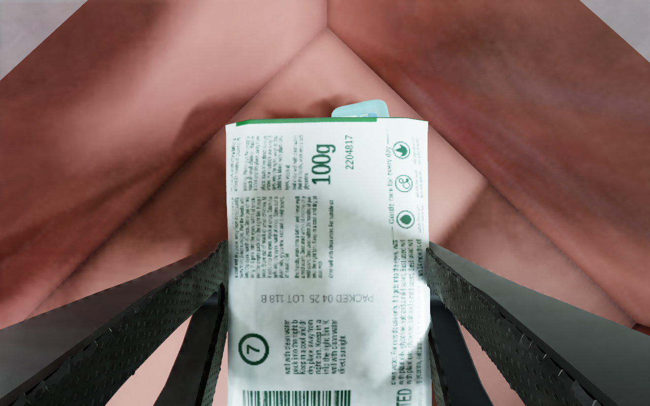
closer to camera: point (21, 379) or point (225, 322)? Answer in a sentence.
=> Point (21, 379) is nearer.
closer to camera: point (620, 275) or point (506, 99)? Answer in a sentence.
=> Point (506, 99) is nearer.
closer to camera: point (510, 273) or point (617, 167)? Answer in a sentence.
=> Point (617, 167) is nearer.
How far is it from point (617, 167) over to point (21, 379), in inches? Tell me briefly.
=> approx 4.7 in
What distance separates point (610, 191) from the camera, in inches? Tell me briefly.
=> Roughly 3.5 in.
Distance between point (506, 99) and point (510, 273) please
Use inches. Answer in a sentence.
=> I get 3.0 in.
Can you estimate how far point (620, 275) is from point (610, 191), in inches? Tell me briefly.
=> 1.9 in or so.
